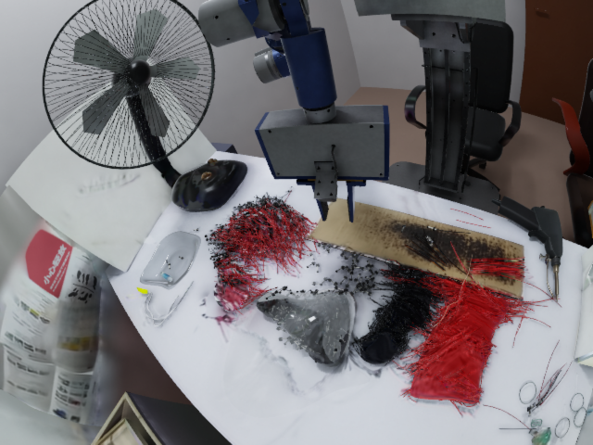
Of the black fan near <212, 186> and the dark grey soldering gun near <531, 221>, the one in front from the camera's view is the dark grey soldering gun.
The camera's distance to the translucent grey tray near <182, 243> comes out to 613 mm.
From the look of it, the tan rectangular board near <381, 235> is 458 mm from the camera.
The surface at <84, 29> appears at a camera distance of 603 mm.
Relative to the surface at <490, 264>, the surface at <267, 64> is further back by 75 mm.
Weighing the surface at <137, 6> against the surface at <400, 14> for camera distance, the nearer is the surface at <400, 14>.
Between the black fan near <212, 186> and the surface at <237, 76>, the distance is 1064 mm.
